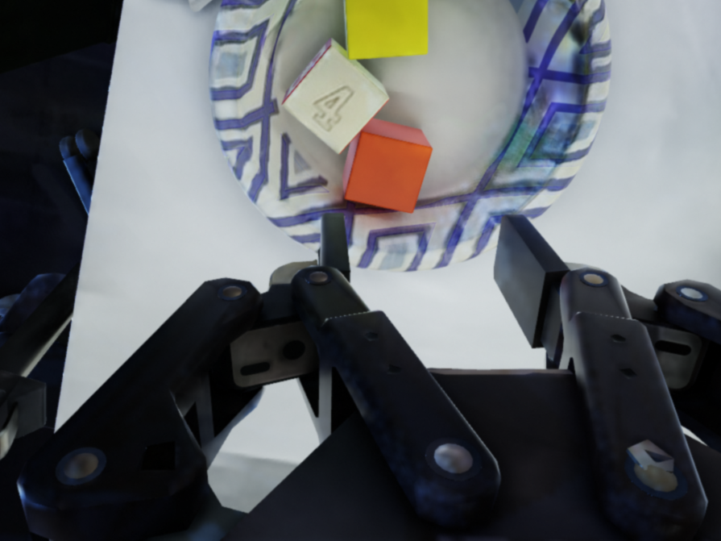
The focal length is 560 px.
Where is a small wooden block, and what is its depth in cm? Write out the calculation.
Pixel: (337, 87)
Edge pixels: (307, 127), (362, 65)
Size in the image = sqrt((362 - 307)**2 + (127 - 65)**2) = 83 px
True size ~ 3.5 cm
Depth = focal length * true size / size in the image = 560 * 3.5 / 83 = 23.6 cm
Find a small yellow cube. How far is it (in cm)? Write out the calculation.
Pixel: (398, 30)
Edge pixels: (343, 15), (427, 11)
Size in the image = sqrt((427 - 343)**2 + (15 - 11)**2) = 84 px
True size ~ 3.0 cm
Depth = focal length * true size / size in the image = 560 * 3.0 / 84 = 20.0 cm
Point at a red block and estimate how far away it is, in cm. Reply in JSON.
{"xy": [385, 156], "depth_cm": 22.6}
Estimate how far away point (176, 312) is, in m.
0.11
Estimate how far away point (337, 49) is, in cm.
21.3
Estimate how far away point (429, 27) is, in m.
0.23
